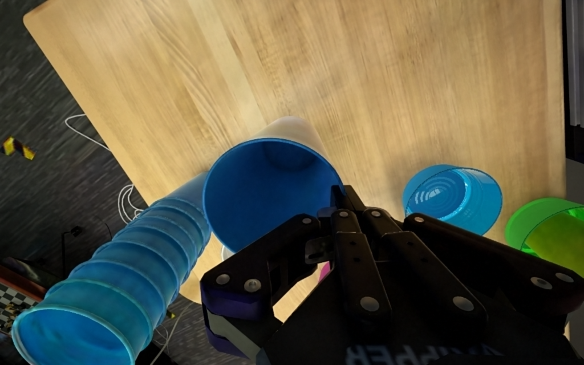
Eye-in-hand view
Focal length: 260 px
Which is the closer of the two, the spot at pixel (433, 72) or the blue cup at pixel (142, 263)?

The blue cup at pixel (142, 263)

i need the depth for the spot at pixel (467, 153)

35.6cm

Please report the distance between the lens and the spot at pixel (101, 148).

139.9cm

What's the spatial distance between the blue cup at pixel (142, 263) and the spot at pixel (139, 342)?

5.2cm

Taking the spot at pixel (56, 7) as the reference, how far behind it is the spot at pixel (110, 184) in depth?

116.6cm

